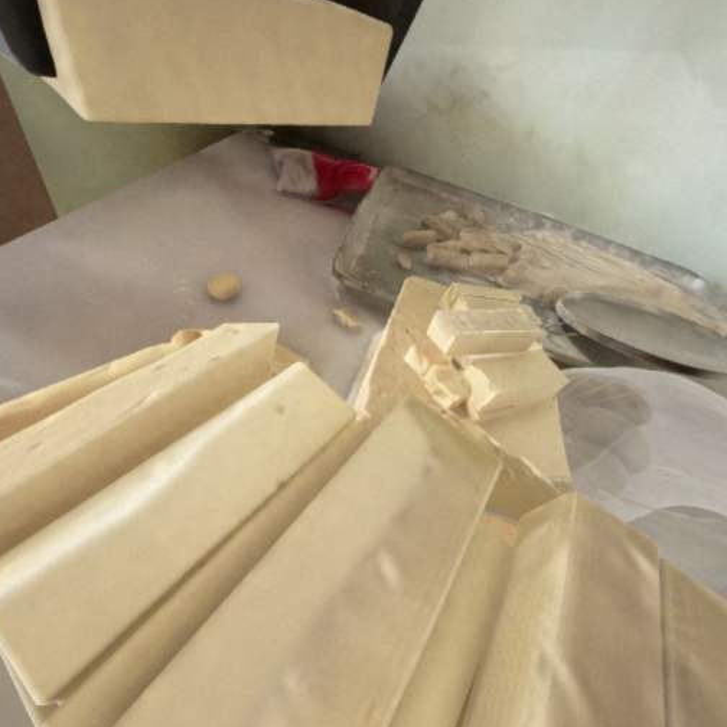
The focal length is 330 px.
The round metal sieve at (644,338) has a depth from the camera of 46 centimeters.
Seen from the camera, the spot at (297,146) lies at a depth of 58 centimeters.
Of the spot at (667,674) and the cheese stick at (488,336), the more distant from the viewpoint is the cheese stick at (488,336).
The spot at (584,708) has a depth from the camera of 3 centimeters.
The spot at (296,618) lies at roughly 3 centimeters from the camera.
The spot at (414,206) is at a depth of 58 centimeters.
